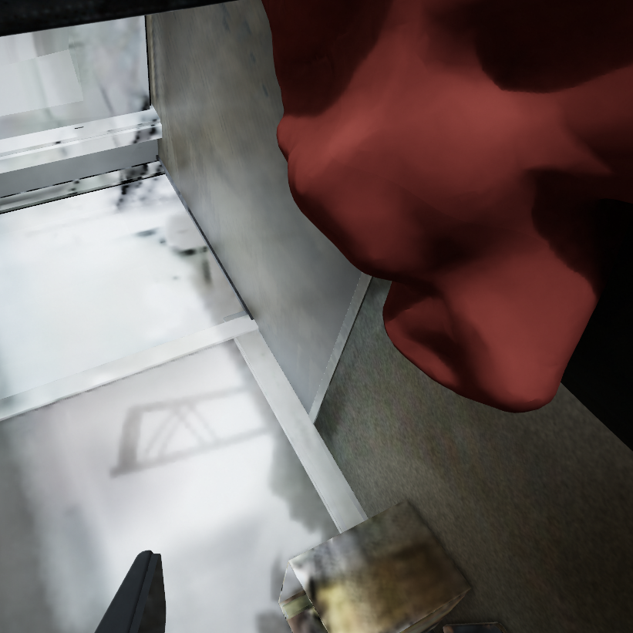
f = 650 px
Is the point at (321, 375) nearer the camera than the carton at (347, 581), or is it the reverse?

the carton at (347, 581)

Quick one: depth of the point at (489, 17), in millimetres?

103mm

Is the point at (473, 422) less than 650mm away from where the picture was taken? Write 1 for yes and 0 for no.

0

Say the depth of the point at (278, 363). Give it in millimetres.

2013mm

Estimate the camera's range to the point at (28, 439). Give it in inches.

69.9in

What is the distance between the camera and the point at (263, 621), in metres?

1.580m

